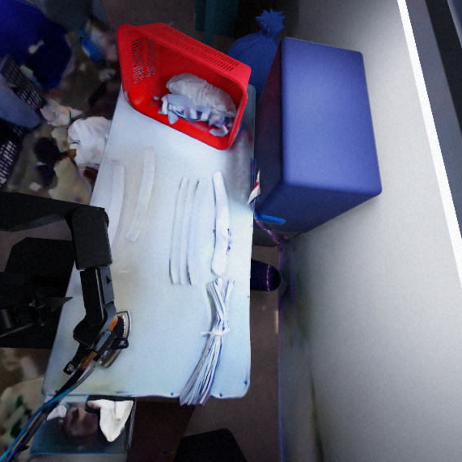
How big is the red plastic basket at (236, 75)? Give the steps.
True size ≈ 57.9 cm
Opposite edges: (118, 52), (243, 111)
Size in pixels = √((243 − 118)² + (111 − 52)²) = 138 px
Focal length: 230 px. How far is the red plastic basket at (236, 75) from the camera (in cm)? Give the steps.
Distance = focal length × true size ÷ size in pixels = 230 × 57.9 ÷ 138 = 96.5 cm
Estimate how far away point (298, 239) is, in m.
1.507
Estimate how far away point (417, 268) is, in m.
0.692
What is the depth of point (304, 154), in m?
0.791
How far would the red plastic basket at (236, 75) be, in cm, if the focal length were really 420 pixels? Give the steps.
Distance = focal length × true size ÷ size in pixels = 420 × 57.9 ÷ 138 = 176.2 cm
